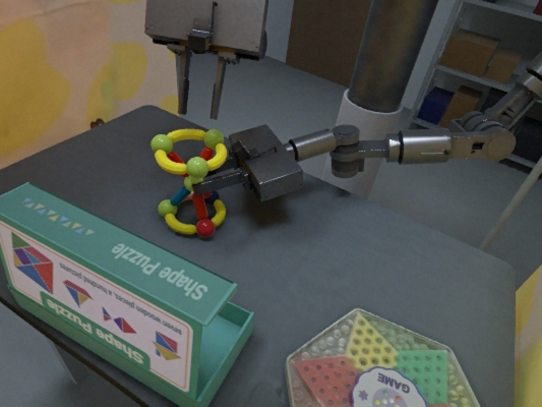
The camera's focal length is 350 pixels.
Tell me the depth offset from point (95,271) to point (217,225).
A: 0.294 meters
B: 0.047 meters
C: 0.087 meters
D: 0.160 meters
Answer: A
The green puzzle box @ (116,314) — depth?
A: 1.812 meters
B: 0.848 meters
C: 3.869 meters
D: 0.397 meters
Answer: D
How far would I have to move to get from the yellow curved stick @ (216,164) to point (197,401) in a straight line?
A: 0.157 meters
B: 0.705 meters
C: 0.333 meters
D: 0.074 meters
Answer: C
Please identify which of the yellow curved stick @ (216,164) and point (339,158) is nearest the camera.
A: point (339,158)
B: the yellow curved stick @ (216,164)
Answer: B
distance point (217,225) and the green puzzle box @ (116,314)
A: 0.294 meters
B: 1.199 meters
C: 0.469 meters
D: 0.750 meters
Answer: A
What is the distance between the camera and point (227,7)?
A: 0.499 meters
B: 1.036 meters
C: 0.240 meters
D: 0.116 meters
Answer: A
